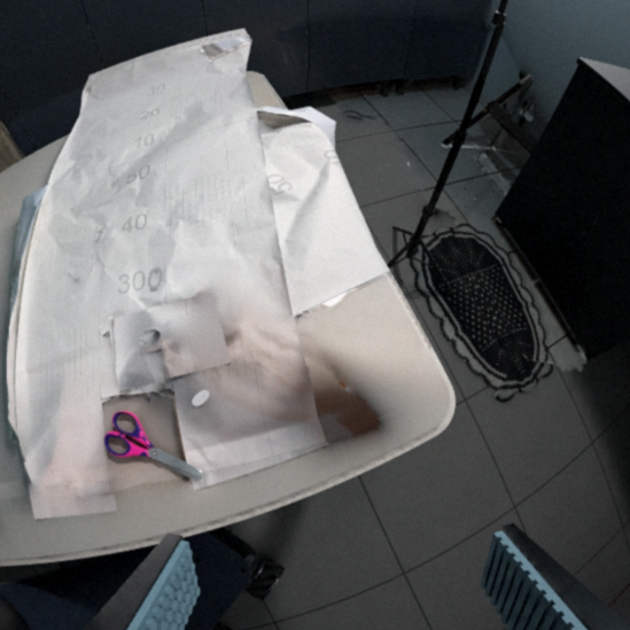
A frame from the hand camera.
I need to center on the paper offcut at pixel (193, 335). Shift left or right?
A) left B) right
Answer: A)
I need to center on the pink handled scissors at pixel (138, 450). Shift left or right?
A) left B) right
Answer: A)
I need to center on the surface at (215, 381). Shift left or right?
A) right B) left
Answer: B)
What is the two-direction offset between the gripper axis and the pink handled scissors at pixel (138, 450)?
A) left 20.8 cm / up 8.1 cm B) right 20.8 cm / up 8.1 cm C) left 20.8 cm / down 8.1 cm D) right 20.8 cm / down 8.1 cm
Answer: C)
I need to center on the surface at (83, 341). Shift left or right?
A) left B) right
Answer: A)
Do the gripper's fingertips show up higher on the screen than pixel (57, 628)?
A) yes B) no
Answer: A)
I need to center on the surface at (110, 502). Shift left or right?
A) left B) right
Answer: A)
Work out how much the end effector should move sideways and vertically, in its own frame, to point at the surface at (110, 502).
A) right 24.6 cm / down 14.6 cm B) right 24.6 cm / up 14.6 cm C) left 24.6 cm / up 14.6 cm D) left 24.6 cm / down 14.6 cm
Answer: D)
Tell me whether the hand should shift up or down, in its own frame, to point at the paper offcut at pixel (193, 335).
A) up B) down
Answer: A)
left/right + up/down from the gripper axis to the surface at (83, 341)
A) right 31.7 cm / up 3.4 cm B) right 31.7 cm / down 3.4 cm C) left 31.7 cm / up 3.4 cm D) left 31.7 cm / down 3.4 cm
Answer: C)
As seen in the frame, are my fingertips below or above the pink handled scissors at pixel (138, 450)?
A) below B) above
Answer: A)
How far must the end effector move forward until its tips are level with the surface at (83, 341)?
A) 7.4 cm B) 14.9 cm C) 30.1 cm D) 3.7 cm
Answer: C)
